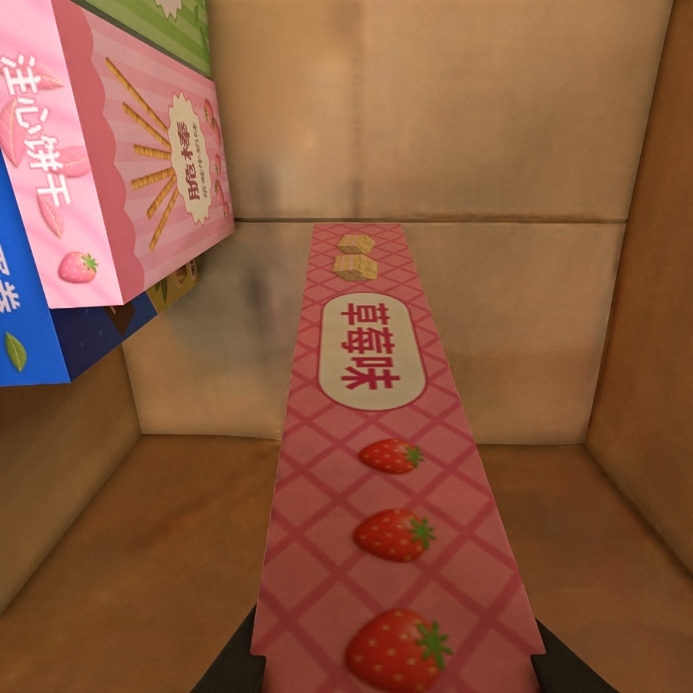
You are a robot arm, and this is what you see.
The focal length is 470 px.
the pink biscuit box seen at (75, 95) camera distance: 0.124 m.
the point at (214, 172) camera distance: 0.251 m.
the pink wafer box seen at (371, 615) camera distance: 0.066 m.
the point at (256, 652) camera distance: 0.062 m.
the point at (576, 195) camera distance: 0.284 m.
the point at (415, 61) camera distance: 0.259 m.
